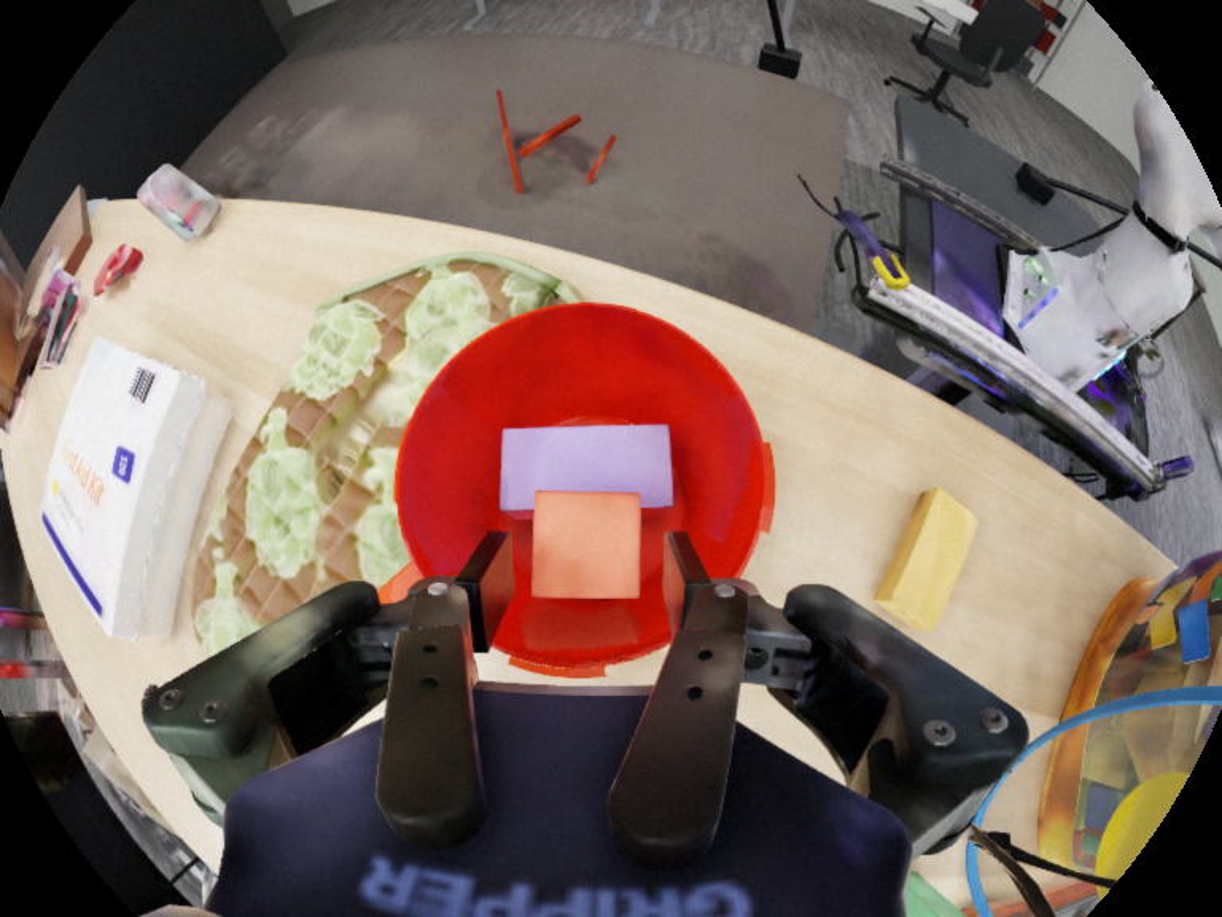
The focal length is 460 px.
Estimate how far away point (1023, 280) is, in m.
0.390
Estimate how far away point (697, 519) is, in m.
0.218
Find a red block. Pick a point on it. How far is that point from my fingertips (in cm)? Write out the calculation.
Where the fingertips would meet: at (589, 558), depth ≈ 13.9 cm
Red block: at (597, 550), depth ≈ 14.9 cm
Forward = object depth − fingertip depth = 14.9 − 13.9 = 1.0 cm
Right of the fingertips ≈ 0.2 cm
Down from the fingertips ≈ -0.1 cm
Total distance = √(forward² + right² + down²) = √(1.0² + 0.2² + (-0.1)²) = 1.0 cm
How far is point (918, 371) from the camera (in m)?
0.656
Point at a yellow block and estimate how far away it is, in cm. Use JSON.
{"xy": [918, 558], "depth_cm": 20.1}
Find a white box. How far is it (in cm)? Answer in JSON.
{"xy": [163, 416], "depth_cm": 19.7}
